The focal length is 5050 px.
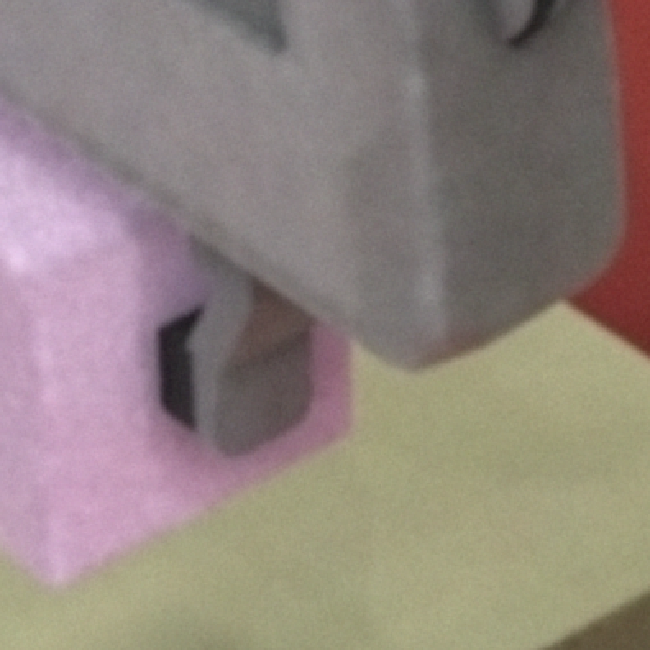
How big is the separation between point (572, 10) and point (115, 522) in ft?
0.426

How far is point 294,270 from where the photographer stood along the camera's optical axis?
664mm

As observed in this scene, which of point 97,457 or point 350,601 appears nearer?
point 97,457

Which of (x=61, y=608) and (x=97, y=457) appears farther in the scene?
(x=61, y=608)

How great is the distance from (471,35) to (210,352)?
0.307ft

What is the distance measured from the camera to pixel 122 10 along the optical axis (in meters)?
0.673

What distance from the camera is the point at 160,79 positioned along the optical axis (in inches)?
26.47

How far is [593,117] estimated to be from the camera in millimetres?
649

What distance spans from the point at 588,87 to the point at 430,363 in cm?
4.1

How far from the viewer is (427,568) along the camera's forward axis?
31.36 inches

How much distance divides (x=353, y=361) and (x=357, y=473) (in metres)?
0.031

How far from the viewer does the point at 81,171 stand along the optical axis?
28.16 inches

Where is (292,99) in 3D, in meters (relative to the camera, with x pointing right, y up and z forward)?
(-0.004, 0.029, 0.649)

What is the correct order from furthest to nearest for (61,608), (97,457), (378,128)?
(61,608)
(97,457)
(378,128)

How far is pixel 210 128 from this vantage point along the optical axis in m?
0.667

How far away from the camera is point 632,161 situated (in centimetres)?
92.5

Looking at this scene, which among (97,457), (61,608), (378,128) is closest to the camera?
(378,128)

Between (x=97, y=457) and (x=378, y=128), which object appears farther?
(x=97, y=457)

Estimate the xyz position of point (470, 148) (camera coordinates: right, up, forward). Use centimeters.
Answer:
(1.8, 2.2, 63.7)

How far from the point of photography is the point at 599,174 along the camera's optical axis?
654 mm

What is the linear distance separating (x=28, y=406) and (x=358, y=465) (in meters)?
0.117

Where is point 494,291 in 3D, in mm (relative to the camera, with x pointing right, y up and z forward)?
(22, 4, 650)
